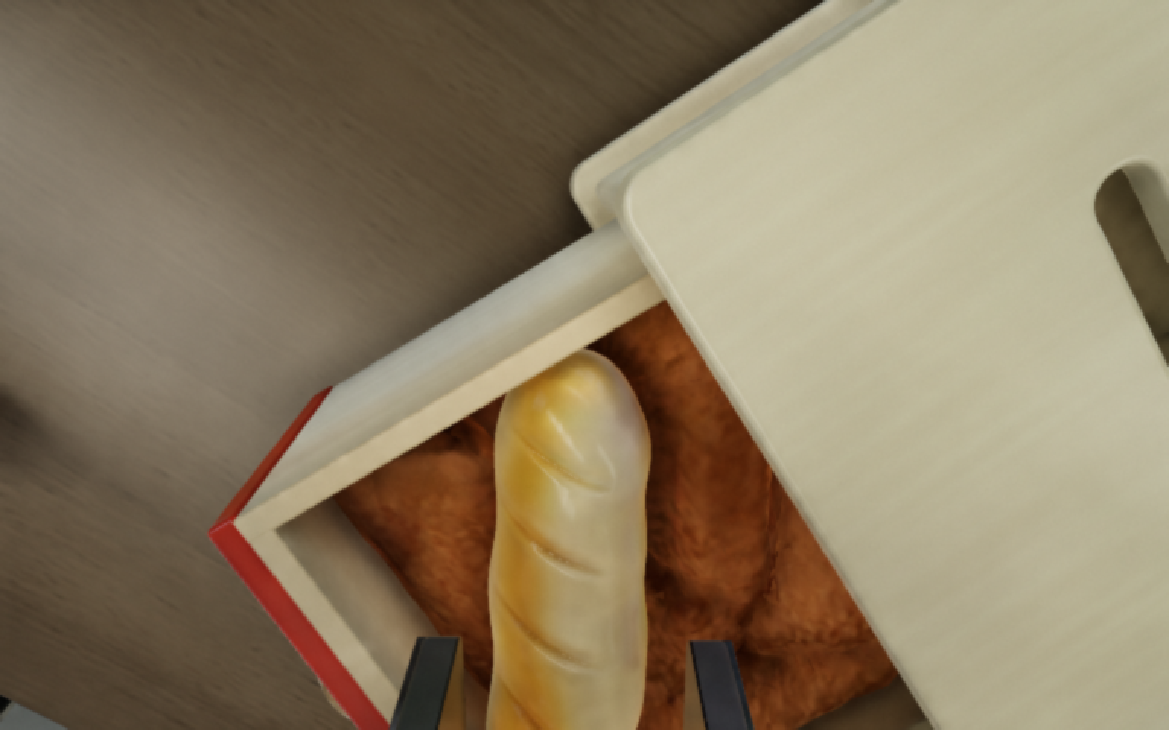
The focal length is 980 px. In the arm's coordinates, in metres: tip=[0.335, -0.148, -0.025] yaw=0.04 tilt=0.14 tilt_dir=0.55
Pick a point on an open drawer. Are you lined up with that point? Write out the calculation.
Open drawer: at (443, 365)
Where the gripper would land: (564, 635)
Error right in the image: about -0.022 m
Error up in the image: about 0.048 m
Image right, in the arm's axes = (cos(yaw), sin(yaw)) = (cos(0.04), sin(0.04)) = (0.999, 0.040)
Image up, in the arm's axes = (-sin(yaw), cos(yaw)) = (-0.040, 0.999)
Move = error right * image right + error up * image up = -0.022 * (0.999, 0.040) + 0.048 * (-0.040, 0.999) = (-0.024, 0.047) m
Goal = tip + move = (0.335, -0.148) + (-0.024, 0.047) = (0.311, -0.101) m
Distance to move = sqrt((-0.024)^2 + 0.047^2) = 0.053 m
Lined up (within 0.02 m)? 0.053 >= 0.02, so no
